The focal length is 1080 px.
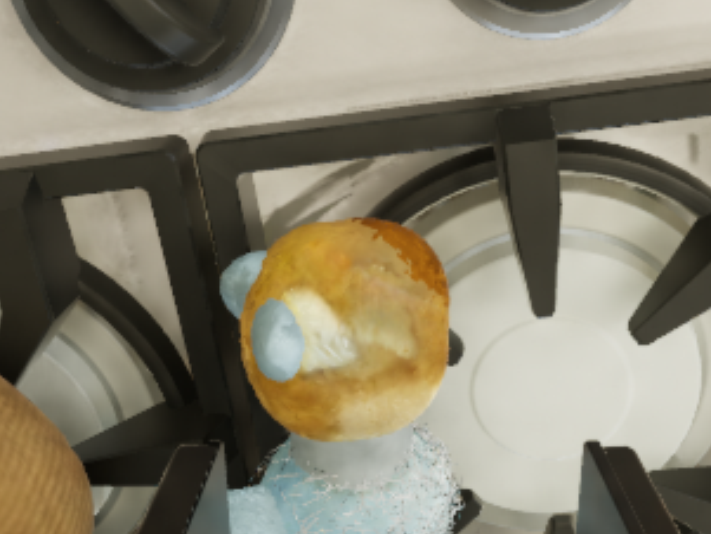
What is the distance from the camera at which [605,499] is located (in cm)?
15.0

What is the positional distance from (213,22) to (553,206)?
0.249ft

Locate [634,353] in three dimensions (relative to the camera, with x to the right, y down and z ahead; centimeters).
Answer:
(6.4, 2.0, 24.4)

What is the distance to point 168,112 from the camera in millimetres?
236

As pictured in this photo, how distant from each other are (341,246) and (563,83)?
67mm

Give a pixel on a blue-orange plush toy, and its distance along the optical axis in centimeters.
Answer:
(327, 513), 20.6 centimeters

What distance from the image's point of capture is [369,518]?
0.207 metres

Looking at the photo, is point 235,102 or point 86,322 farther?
point 86,322

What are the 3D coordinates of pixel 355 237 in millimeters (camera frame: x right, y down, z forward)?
(0, -5, 194)

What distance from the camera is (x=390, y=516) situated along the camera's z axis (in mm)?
208

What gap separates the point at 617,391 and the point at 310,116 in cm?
9.4

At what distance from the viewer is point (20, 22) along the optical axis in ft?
0.759

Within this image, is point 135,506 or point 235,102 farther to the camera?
point 135,506

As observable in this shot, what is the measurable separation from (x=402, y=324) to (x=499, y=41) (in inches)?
2.78

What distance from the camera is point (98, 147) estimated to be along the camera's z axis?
23.7 centimetres

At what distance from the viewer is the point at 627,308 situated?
24.1 cm

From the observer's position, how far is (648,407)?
24.9 cm

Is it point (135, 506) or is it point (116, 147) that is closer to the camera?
point (116, 147)
